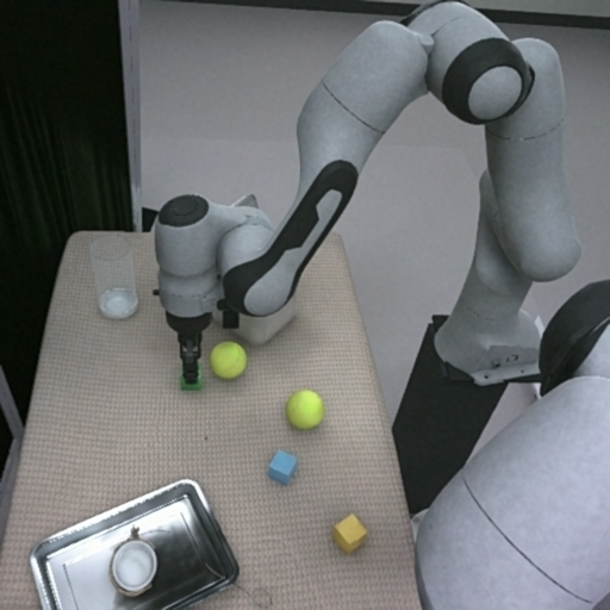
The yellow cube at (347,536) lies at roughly 37.6 in from the camera.
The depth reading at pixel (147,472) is 40.7 in.
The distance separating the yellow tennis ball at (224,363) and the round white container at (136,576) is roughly 14.6 in.
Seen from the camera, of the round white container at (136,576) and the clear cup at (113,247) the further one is the clear cup.
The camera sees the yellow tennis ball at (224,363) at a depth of 44.7 in.
